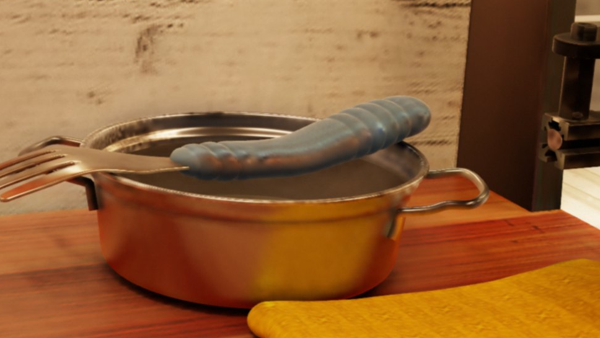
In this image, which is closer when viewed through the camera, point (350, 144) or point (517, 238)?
point (350, 144)

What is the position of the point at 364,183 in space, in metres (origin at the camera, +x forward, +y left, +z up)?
(0.409, -0.019, -0.005)

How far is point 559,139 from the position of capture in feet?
0.975

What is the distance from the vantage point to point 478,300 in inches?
13.80

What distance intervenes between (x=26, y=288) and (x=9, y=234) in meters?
0.044

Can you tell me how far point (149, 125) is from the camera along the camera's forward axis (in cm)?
40.9

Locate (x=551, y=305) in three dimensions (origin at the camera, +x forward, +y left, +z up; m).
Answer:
(0.343, -0.064, -0.035)

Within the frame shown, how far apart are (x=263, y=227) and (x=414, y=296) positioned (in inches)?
1.83

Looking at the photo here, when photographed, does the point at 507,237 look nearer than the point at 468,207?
No

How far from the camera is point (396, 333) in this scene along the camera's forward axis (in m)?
0.327

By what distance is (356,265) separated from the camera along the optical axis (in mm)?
353

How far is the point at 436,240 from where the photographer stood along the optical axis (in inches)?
16.31

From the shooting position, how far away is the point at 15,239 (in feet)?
1.300

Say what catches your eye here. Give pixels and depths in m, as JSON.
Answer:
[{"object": "blue handled fork", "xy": [362, 132], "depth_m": 0.383}]

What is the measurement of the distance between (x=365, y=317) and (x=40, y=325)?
0.266ft

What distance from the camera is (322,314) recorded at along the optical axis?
334mm

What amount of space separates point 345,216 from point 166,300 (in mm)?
54

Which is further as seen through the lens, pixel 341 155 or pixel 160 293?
pixel 341 155
